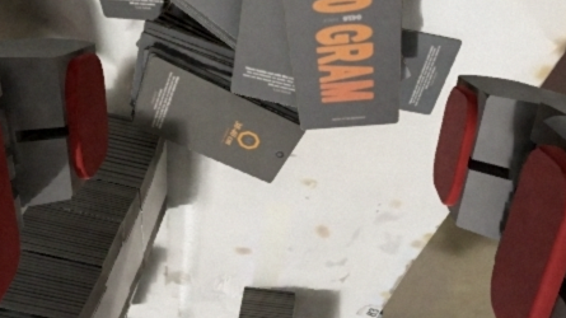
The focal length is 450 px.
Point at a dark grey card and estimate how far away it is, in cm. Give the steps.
Location: (350, 73)
Opposite edges: (287, 35), (401, 21)
Size in pixels = sqrt((401 - 287)^2 + (35 - 21)^2) = 115 px
True size ≈ 4.9 cm
Depth = focal length * true size / size in pixels = 450 * 4.9 / 115 = 19.2 cm
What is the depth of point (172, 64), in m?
0.232
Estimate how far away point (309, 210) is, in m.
0.356
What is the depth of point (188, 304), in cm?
47.3
